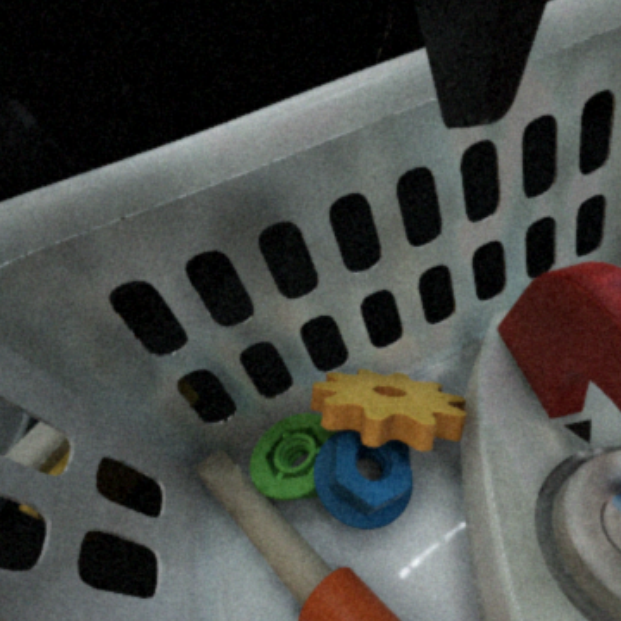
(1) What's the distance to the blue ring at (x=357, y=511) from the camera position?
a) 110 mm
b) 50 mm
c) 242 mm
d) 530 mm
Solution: a) 110 mm
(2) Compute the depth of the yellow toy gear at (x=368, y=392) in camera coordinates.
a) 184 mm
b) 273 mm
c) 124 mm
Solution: c) 124 mm
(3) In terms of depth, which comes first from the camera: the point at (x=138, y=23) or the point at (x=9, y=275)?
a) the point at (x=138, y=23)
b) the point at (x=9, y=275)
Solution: b) the point at (x=9, y=275)
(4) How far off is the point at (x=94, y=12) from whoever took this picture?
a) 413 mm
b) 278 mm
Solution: a) 413 mm
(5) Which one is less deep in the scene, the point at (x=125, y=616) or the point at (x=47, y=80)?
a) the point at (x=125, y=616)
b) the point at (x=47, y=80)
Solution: a) the point at (x=125, y=616)
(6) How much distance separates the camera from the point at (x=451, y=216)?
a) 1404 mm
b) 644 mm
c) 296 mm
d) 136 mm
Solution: d) 136 mm
